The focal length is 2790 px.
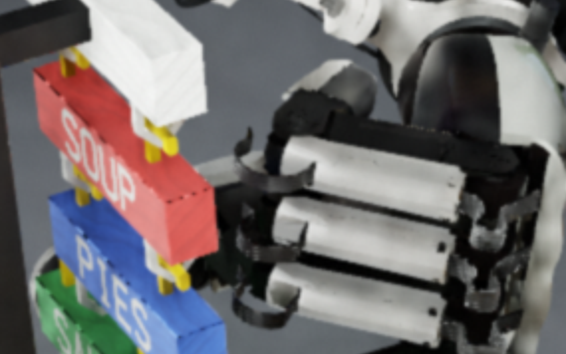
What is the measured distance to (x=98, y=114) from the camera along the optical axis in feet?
2.490

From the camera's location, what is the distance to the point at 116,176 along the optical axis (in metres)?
0.746

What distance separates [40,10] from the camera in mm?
726

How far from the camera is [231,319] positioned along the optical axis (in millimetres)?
958

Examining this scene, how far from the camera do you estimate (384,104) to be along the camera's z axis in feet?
3.526

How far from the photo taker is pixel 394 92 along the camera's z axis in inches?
36.20

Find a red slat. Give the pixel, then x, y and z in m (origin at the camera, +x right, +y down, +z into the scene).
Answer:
(181, 227), at (-0.026, 0.013, 0.725)

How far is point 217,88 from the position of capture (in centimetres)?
109.2

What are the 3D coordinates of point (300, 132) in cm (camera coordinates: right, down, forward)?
(0.5, -1.3, 78.3)

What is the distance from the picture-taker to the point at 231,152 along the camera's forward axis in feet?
3.449

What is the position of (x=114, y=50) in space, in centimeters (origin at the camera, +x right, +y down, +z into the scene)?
(-4.3, -3.2, 71.8)
